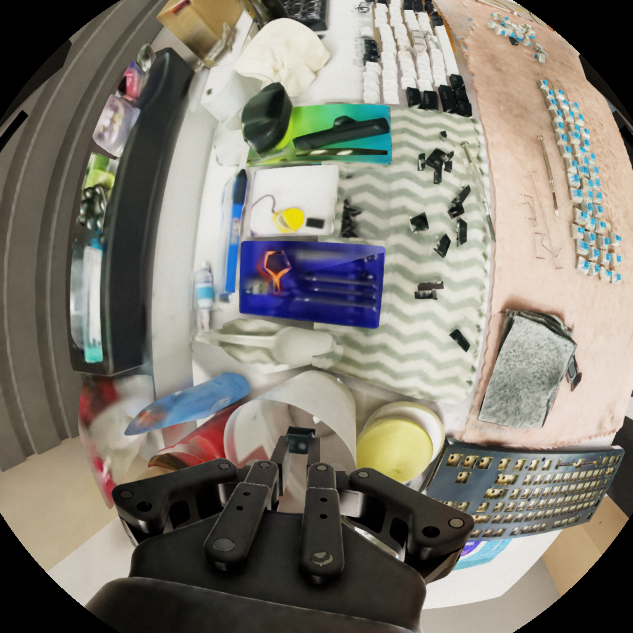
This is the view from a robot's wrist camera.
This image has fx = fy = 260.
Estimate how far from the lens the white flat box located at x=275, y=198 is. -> 211mm
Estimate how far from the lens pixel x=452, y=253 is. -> 188mm
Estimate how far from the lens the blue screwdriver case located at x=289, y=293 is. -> 218mm
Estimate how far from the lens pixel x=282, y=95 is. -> 167mm
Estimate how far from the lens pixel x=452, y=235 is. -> 187mm
